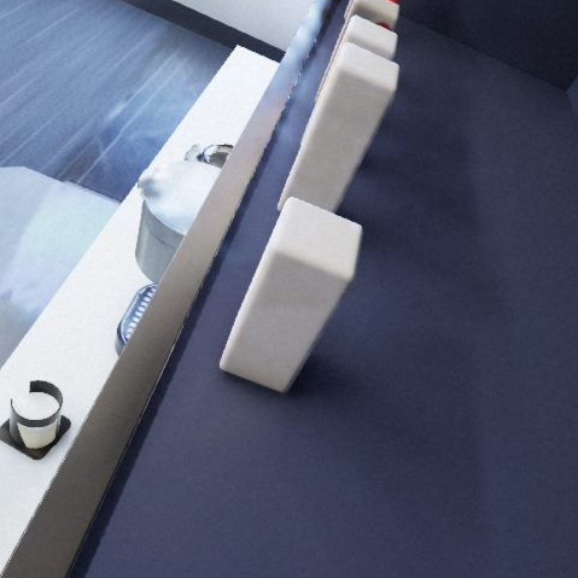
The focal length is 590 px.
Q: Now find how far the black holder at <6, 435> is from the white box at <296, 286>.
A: about 777 mm
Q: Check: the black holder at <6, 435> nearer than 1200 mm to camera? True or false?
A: true
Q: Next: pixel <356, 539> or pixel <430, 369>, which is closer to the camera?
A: pixel <356, 539>
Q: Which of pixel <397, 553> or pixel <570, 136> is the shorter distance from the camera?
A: pixel <397, 553>
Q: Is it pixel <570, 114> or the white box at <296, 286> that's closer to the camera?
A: the white box at <296, 286>
